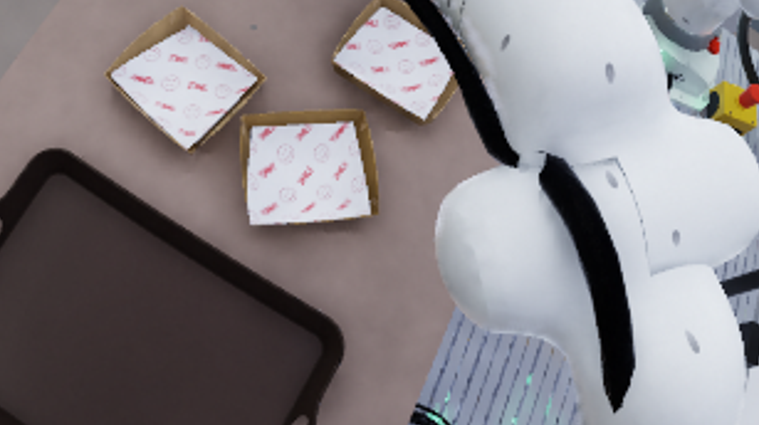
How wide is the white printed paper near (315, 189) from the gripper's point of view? I'd put it at 131 millimeters.
